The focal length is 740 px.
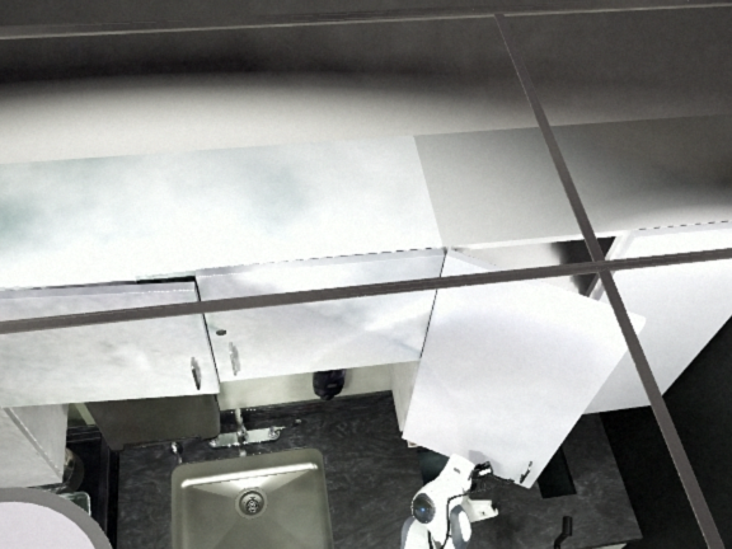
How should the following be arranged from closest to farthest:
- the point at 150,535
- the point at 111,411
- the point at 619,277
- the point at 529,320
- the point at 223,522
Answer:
the point at 529,320 → the point at 619,277 → the point at 111,411 → the point at 150,535 → the point at 223,522

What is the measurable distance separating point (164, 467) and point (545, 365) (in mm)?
1530

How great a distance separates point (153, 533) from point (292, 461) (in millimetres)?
539

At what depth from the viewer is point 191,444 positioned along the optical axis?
2.63 meters

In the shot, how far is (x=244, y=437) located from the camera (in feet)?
8.55

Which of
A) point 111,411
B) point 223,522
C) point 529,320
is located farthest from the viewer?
point 223,522

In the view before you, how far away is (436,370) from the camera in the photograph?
1.81 m

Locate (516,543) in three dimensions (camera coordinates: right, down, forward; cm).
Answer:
(50.7, 90.5, 249.6)

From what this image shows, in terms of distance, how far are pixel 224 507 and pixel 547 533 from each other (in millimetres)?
1130

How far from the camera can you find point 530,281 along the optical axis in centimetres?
142.5

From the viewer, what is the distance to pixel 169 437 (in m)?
2.26

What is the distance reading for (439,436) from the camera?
2.09 meters

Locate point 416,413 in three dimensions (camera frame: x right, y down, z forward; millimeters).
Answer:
(138, 381, 2034)

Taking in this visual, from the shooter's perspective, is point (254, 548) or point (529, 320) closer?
point (529, 320)

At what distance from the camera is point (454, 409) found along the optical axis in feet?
6.34

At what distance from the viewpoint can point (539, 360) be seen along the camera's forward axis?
5.263 ft

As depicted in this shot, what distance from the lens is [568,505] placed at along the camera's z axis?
2.58 meters

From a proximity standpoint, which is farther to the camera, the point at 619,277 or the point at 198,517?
the point at 198,517

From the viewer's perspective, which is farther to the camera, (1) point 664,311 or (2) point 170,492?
(2) point 170,492

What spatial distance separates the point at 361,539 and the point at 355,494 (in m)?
0.15

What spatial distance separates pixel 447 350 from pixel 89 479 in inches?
56.86

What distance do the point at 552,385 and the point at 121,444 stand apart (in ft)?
4.31

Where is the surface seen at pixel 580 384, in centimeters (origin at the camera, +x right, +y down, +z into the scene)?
(46.8, 24.0, 161.6)
